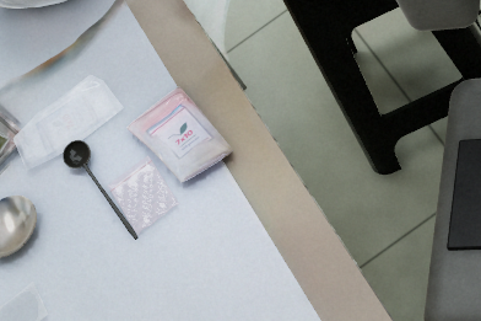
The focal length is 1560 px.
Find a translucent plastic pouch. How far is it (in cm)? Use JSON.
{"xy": [93, 106], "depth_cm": 210.2}
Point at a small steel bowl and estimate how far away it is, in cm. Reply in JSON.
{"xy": [11, 212], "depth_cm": 205.7}
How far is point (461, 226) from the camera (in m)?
2.48
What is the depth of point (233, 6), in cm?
318.7
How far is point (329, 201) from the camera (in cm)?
285.1
